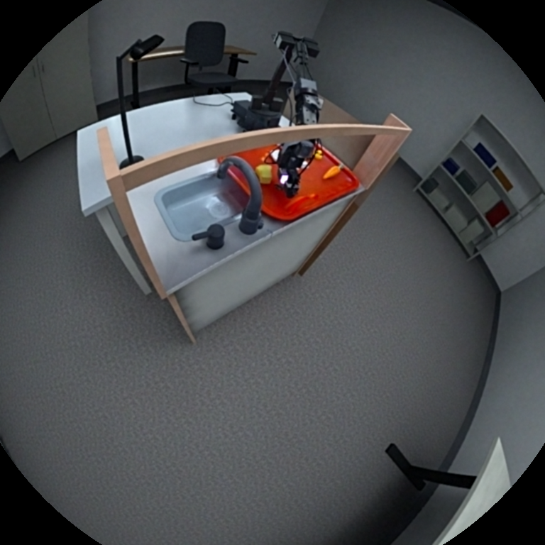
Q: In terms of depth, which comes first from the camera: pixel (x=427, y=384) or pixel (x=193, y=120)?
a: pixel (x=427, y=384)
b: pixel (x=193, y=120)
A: b
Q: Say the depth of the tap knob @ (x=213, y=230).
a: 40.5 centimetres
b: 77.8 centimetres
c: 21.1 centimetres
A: a
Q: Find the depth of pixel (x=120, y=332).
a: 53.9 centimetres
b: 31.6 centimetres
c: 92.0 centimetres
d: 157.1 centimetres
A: c
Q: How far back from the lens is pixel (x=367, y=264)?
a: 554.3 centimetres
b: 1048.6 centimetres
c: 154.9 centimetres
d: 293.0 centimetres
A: c
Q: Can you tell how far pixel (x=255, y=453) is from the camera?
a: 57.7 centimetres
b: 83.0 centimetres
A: b
